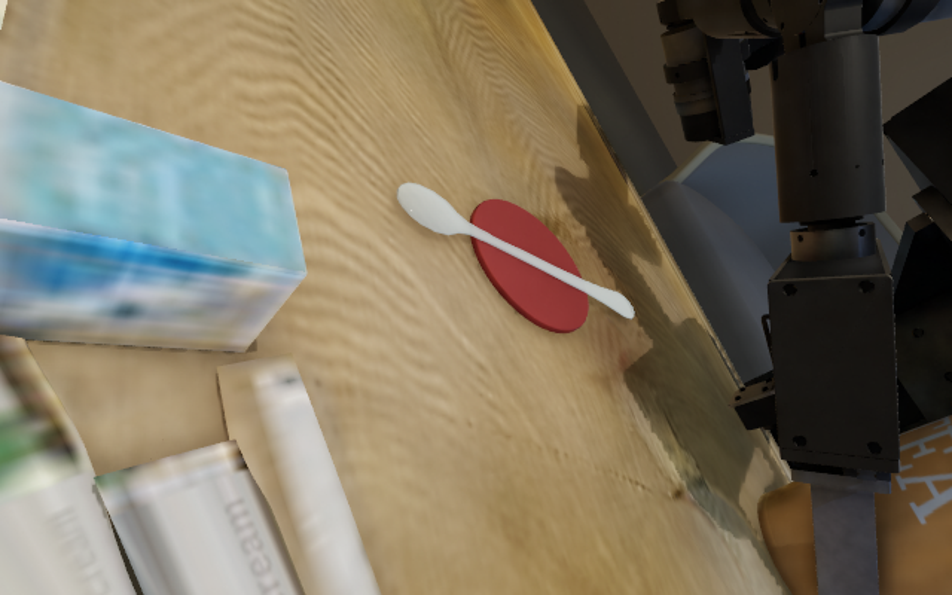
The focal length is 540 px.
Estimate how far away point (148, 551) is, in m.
0.111
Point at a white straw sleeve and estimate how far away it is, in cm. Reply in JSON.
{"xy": [339, 555], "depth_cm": 14.4}
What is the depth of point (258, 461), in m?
0.143
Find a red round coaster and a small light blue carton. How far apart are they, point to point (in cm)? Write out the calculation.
Red round coaster: pixel (545, 307), depth ≈ 28.1 cm
Small light blue carton: pixel (116, 262), depth ≈ 11.3 cm
Gap across the image ≈ 11.2 cm
Depth gap = 28.1 − 11.3 = 16.8 cm
Straight-line distance = √(gap across the image² + depth gap²) = √(11.2² + 16.8²) = 20.2 cm
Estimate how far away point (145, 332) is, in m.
0.137
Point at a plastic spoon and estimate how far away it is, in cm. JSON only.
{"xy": [427, 201], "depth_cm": 25.2}
